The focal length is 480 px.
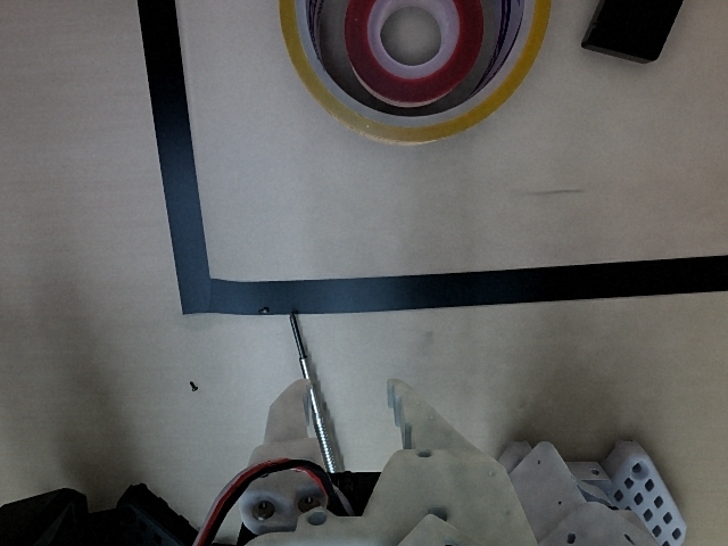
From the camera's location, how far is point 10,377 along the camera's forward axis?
0.25 m

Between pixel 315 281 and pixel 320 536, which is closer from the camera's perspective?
pixel 320 536

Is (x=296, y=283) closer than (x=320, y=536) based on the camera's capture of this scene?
No

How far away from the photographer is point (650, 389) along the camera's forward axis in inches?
9.67

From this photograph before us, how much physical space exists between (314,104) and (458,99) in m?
0.07

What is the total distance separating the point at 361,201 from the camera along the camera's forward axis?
8.95 inches

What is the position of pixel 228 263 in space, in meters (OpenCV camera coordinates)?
(-0.067, -0.005, 0.236)

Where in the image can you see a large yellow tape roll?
(303, 33)

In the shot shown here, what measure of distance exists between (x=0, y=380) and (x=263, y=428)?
0.14 metres

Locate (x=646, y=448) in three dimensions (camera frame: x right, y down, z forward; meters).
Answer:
(0.148, 0.092, 0.253)

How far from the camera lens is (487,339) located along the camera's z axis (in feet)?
0.79

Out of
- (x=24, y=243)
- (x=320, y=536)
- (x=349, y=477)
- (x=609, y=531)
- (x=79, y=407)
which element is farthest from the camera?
(x=79, y=407)

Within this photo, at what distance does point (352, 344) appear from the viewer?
244 millimetres

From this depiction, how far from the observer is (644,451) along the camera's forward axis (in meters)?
0.24

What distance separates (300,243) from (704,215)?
0.19 metres

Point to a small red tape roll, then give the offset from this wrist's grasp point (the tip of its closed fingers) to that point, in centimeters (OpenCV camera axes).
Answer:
[363, 34], offset (0.6, -14.1, 0.1)

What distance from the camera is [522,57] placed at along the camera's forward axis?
0.17 metres

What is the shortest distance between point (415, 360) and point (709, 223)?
5.96 inches

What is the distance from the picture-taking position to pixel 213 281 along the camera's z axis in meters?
0.24
